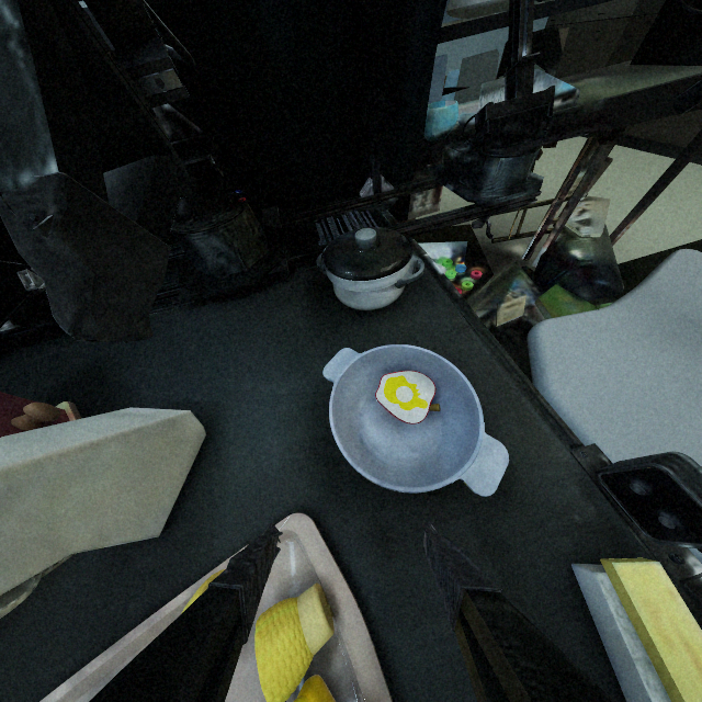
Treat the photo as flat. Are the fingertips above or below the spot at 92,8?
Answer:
below
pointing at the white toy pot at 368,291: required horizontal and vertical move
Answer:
0.8 inches right, 4.0 inches up
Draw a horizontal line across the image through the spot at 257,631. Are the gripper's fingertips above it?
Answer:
yes
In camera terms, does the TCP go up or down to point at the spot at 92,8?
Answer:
up
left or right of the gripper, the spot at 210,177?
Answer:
left
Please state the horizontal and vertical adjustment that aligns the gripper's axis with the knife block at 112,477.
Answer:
6.7 inches left, 0.9 inches down
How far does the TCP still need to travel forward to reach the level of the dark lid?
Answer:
8.6 inches
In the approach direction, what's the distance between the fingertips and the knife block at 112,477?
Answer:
1.9 inches
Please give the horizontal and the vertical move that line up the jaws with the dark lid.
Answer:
0.4 inches right, 5.8 inches up
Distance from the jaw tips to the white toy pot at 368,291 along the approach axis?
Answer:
8.1 inches
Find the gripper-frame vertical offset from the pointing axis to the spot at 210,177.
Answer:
9.9 inches up
